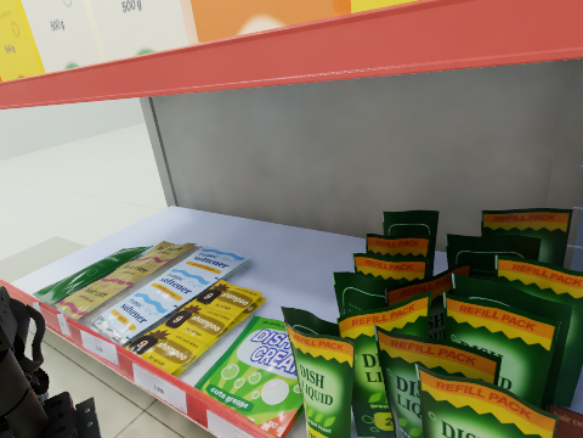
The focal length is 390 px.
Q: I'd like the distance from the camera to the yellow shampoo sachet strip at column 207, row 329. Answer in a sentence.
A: From where the picture was taken, the yellow shampoo sachet strip at column 207, row 329 is about 55.8 centimetres away.
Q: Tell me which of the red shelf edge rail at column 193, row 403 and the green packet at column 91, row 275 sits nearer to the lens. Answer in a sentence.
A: Out of the red shelf edge rail at column 193, row 403 and the green packet at column 91, row 275, closest to the camera is the red shelf edge rail.
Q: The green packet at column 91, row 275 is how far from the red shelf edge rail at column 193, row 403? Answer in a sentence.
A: In the real scene, the red shelf edge rail at column 193, row 403 and the green packet at column 91, row 275 are separated by 39.9 centimetres, point to point.
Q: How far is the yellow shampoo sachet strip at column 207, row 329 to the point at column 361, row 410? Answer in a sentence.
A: The distance of the yellow shampoo sachet strip at column 207, row 329 from the point at column 361, row 410 is about 26.1 centimetres.
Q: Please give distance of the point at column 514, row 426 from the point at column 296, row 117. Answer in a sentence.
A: Measured in 3D, the distance from the point at column 514, row 426 to the point at column 296, row 117 is 62.7 centimetres.
